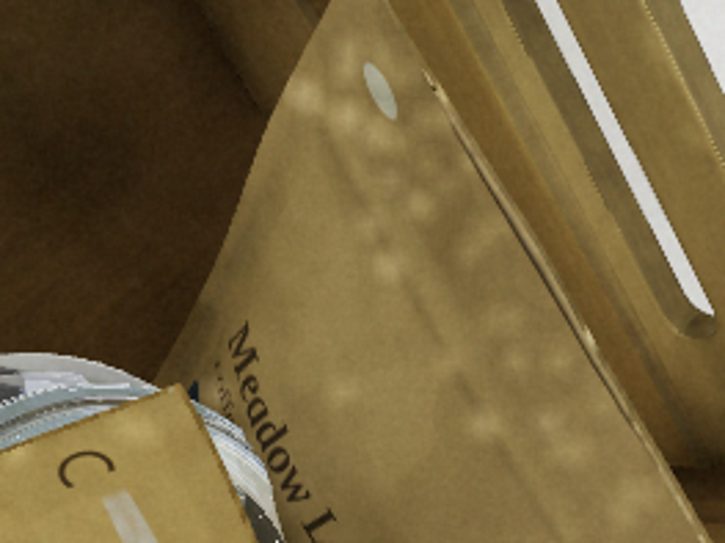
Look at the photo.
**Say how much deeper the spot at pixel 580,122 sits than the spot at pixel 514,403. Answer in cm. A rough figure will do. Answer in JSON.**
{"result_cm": 9}

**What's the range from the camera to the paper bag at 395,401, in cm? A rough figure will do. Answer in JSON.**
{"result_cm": 28}

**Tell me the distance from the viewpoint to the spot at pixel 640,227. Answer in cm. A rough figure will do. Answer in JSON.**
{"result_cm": 37}

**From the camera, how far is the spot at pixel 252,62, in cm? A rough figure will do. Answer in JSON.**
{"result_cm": 41}

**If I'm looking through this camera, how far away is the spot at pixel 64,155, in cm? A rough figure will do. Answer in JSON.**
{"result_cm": 39}

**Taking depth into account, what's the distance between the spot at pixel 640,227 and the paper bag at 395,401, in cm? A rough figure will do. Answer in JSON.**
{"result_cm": 10}

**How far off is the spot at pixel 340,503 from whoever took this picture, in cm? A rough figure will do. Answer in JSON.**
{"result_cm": 30}

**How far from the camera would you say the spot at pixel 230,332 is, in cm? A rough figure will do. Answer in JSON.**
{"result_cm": 32}

